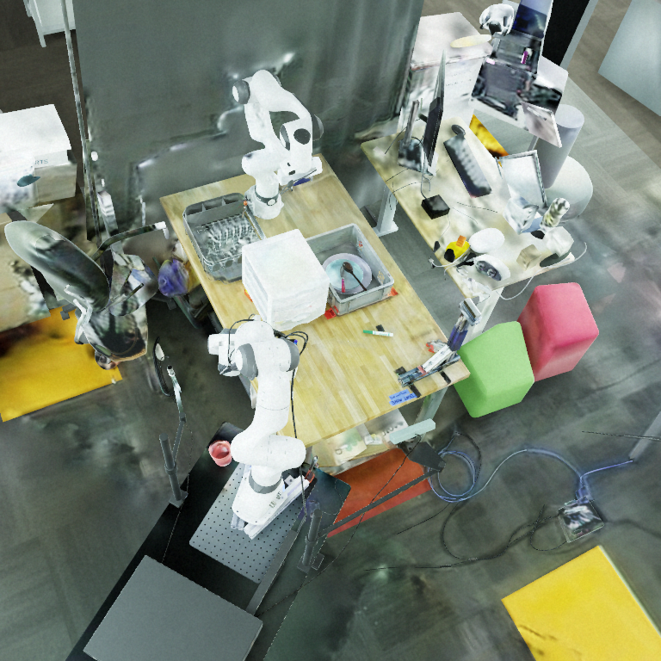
depth of the lilac plate at [367, 276]
I need it in meters.
Answer: 3.40 metres
What depth does the camera see the grey storage bin at [325, 241] at? I need it in meters.
Answer: 3.42 metres
How far into the scene is the red cup at [220, 456], counting from the camera? I need it in meters.
Answer: 2.83 metres
What is the true 3D distance from the lilac plate at [367, 276] to the grey storage bin at [325, 241]? I need it in meters.
Answer: 0.26 metres
